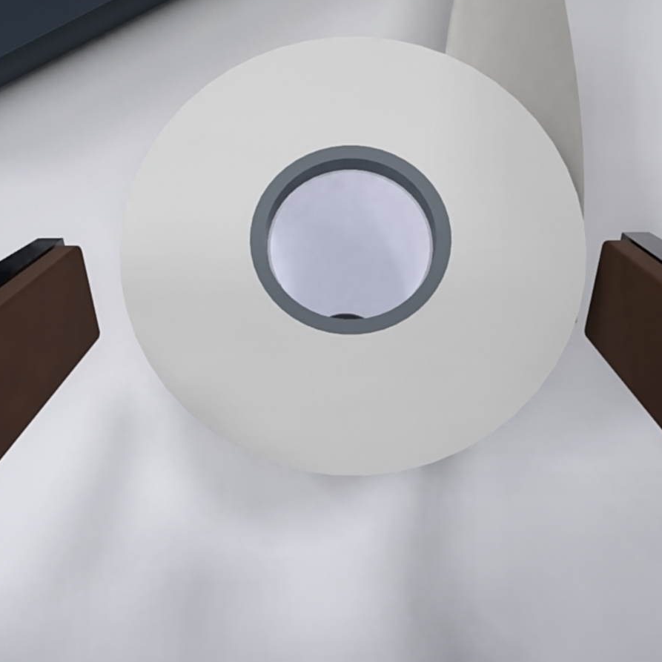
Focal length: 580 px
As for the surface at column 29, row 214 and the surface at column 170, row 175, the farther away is the surface at column 29, row 214.
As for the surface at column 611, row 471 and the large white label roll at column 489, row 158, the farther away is the surface at column 611, row 471.
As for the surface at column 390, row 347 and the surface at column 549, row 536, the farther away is the surface at column 549, row 536.
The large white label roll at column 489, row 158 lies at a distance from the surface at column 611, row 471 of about 108 mm.
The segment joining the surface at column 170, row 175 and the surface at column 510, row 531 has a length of 122 mm.
